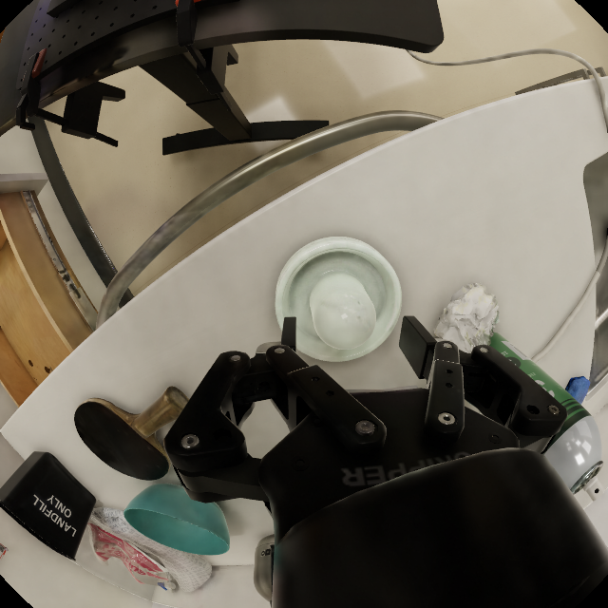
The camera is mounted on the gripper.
What distance is the cord near x=497, y=58 from the camera at, in inches?
Answer:
About 10.1 inches.
does the camera sit more than 6 inches from the teal bowl near x=169, y=526
Answer:
yes
Compute the depth of the spot at pixel x=264, y=389 in camera coordinates. (in inches)
Answer:
The spot at pixel x=264, y=389 sits about 4.6 inches away.
